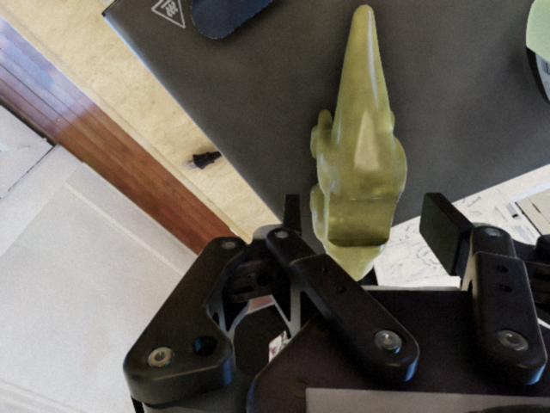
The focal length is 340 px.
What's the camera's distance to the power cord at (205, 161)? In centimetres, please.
44 cm
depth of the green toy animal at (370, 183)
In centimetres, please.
15 cm
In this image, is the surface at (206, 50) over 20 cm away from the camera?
nope
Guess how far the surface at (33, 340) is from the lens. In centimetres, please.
111 cm
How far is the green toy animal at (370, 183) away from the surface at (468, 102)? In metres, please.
0.08 m
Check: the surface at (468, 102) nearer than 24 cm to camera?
yep
